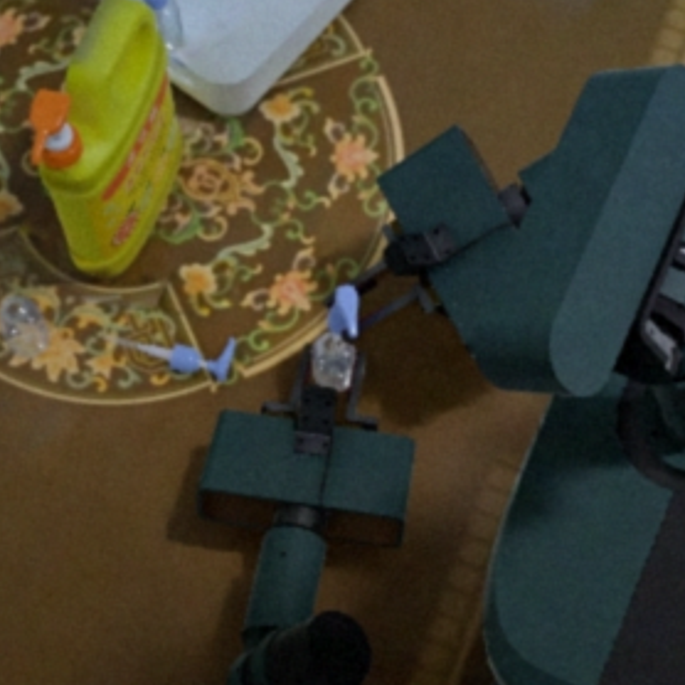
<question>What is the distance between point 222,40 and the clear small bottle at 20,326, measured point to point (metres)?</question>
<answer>0.33 metres.</answer>
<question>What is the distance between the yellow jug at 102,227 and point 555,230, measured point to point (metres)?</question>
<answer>0.69 metres.</answer>
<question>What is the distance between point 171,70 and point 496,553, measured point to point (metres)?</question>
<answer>0.74 metres.</answer>
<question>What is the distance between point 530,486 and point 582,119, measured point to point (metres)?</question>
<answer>0.21 metres.</answer>
